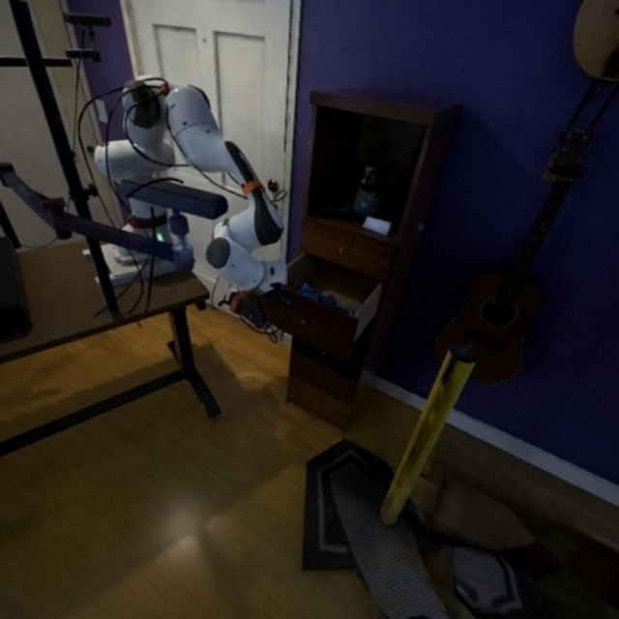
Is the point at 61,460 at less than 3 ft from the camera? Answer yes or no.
No.
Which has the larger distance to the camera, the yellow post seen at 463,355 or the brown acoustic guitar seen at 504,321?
brown acoustic guitar
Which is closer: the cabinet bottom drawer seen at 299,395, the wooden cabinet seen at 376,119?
wooden cabinet
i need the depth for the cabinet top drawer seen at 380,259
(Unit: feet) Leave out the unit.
3.7
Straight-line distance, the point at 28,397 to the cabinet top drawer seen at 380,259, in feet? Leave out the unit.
6.4
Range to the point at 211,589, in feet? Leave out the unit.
4.0
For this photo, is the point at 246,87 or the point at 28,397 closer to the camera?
point at 246,87
